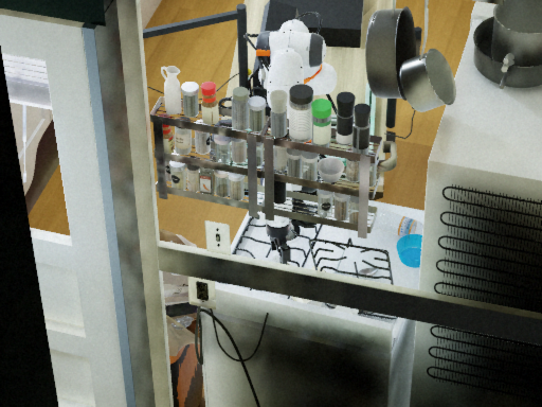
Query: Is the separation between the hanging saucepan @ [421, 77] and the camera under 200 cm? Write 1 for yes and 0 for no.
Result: 0
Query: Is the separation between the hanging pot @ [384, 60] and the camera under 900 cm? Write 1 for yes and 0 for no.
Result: 1
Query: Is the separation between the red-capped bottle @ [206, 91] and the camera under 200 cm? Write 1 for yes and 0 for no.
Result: 0
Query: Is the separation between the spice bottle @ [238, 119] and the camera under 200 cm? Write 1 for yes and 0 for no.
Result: 0
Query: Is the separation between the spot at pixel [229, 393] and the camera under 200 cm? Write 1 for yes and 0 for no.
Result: 0
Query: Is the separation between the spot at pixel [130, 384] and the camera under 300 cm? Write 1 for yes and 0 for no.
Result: 0
